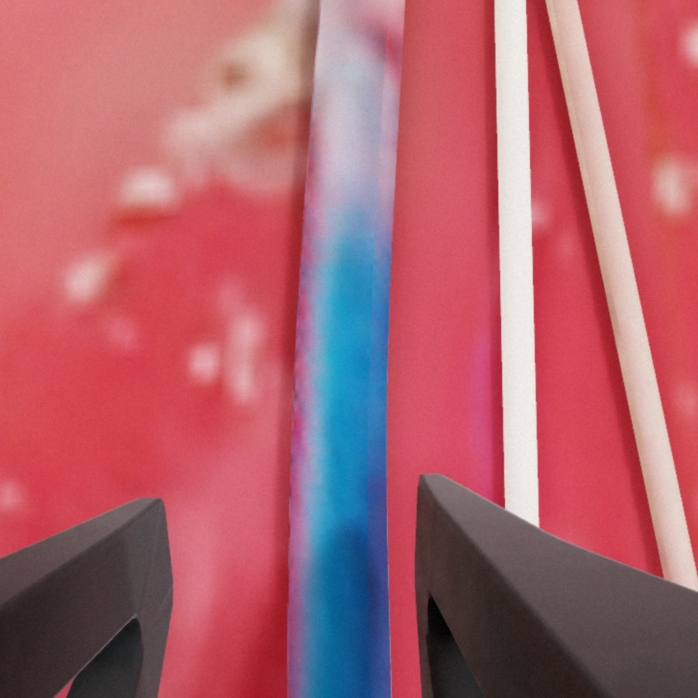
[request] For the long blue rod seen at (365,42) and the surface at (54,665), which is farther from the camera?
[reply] the long blue rod seen at (365,42)
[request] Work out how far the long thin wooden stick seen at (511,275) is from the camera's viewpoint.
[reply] 12.1 centimetres
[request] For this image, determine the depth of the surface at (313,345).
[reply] 11.6 centimetres
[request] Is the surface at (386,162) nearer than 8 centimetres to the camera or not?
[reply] no
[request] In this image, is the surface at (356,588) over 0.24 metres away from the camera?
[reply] no
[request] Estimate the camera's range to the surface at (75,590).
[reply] 6.5 centimetres
